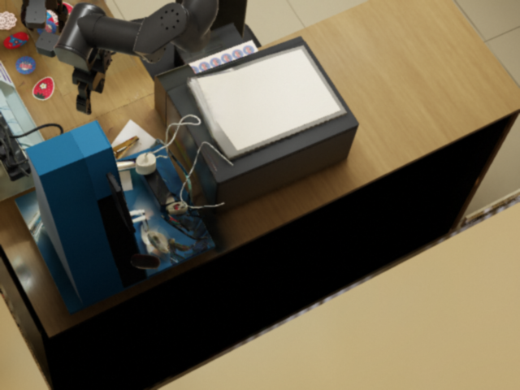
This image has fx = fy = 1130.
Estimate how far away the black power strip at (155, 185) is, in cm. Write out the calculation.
Real size ≈ 9.5 cm
Edges: (149, 173), (167, 206)
Size in pixels = √((167 − 149)² + (206 − 173)²) = 38 px
Distance = focal length × real size / size in pixels = 1130 × 9.5 / 38 = 282.5 cm
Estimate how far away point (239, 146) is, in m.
2.67
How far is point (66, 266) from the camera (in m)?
2.59
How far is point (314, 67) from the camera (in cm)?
279.1
